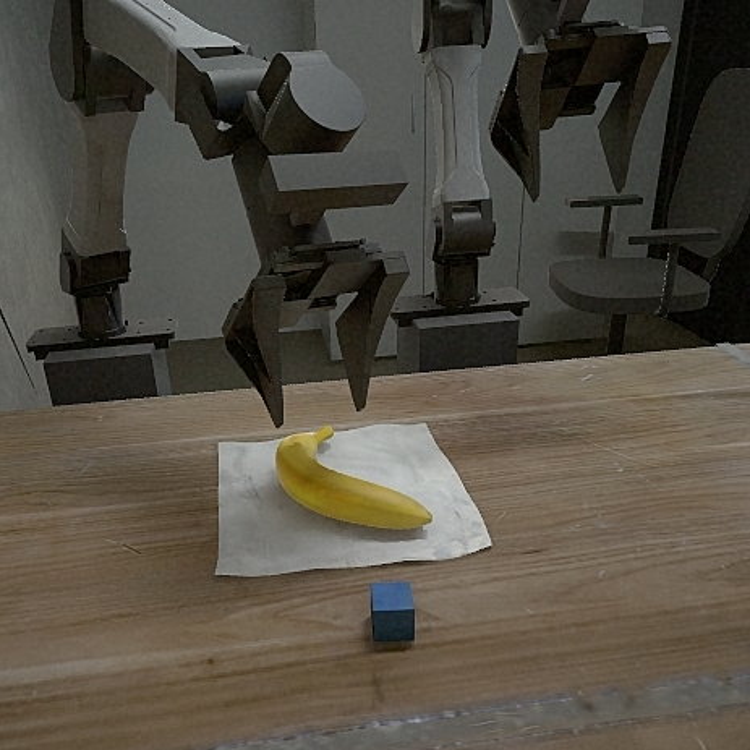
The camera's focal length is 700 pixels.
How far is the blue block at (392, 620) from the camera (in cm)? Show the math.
Actual size ~ 3.5 cm
Opposite edges: (391, 583), (394, 641)
Size in the image = sqrt((394 - 391)**2 + (641 - 583)**2) = 58 px
Distance = focal length * actual size / size in the image = 700 * 3.5 / 58 = 42.2 cm
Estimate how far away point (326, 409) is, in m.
0.74
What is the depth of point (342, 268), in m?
0.48
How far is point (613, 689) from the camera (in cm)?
39.6
